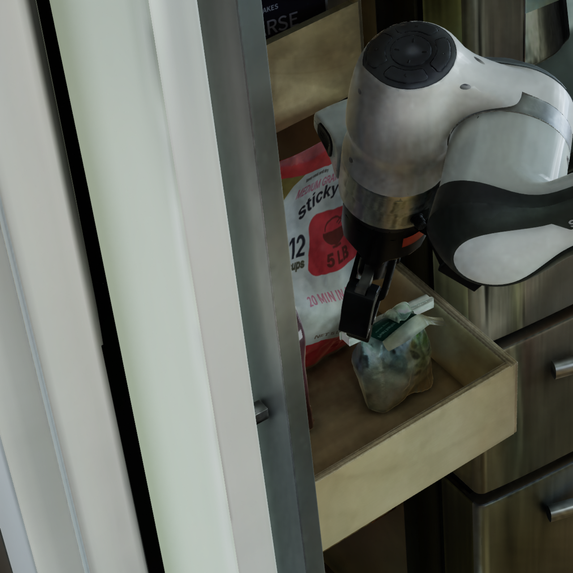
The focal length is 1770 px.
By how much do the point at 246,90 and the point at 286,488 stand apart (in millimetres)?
385

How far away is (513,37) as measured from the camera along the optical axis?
5.387 ft

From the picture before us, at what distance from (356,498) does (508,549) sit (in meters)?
0.488

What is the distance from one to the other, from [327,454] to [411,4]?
0.462 meters

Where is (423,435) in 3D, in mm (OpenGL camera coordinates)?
(134, -145, -1727)

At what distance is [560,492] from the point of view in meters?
2.130

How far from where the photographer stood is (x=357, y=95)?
53.60 inches

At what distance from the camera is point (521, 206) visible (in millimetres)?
1296

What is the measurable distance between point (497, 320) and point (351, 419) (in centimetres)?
19.0

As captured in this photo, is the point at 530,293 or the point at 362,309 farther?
the point at 530,293

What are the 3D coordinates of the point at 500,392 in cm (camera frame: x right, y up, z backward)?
(21.3, -10.6, -176.7)

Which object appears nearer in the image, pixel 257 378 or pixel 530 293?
pixel 257 378

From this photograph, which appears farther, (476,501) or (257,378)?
(476,501)

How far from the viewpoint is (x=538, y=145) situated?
4.399ft

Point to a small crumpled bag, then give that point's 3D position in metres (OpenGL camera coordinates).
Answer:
(395, 357), at (0.112, -0.073, -1.808)

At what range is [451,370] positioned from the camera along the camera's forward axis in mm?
1866

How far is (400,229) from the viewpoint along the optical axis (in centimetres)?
147.8

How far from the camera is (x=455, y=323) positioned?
1808mm
